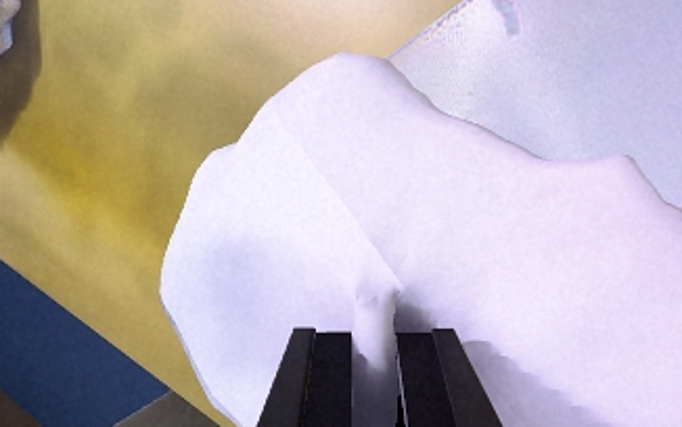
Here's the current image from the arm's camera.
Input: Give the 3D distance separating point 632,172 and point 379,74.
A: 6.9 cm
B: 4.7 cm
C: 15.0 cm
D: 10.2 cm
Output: A: 6.9 cm
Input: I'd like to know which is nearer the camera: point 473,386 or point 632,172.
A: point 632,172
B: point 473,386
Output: B: point 473,386
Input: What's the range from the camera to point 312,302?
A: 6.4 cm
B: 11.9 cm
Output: B: 11.9 cm
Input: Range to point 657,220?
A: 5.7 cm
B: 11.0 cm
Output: B: 11.0 cm
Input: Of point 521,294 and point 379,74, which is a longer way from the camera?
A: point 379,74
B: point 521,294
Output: A: point 379,74
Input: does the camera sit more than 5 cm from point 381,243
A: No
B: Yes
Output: B: Yes
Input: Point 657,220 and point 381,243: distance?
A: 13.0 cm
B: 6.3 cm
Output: B: 6.3 cm
